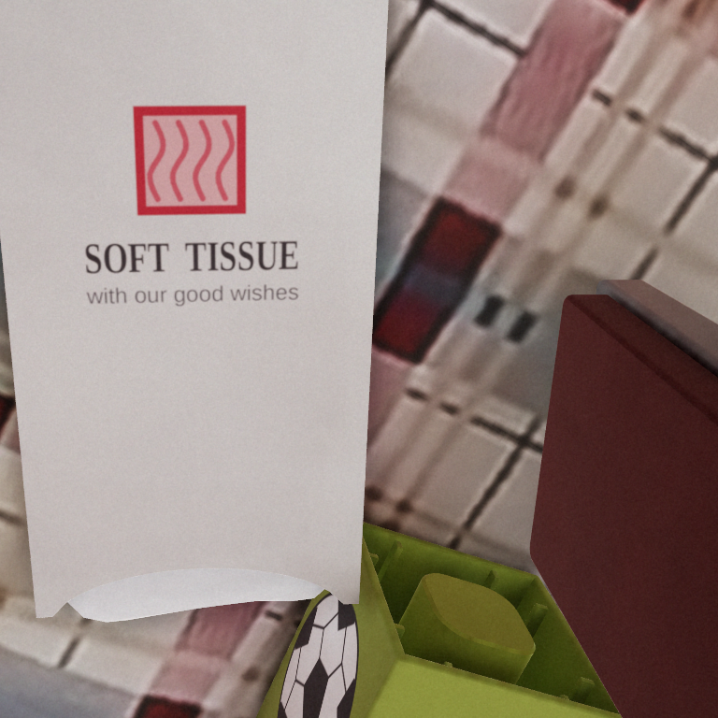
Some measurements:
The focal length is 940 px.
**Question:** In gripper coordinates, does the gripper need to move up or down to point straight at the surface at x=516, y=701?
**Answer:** down

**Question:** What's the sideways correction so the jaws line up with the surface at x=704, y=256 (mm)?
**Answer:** right by 68 millimeters

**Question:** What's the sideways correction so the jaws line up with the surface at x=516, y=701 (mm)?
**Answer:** right by 37 millimeters

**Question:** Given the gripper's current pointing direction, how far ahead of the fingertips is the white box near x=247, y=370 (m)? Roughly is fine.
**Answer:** 0.03 meters

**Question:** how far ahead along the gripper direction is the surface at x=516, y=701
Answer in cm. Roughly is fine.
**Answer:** 2 centimeters

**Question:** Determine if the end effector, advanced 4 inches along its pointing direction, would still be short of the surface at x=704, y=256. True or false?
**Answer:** false

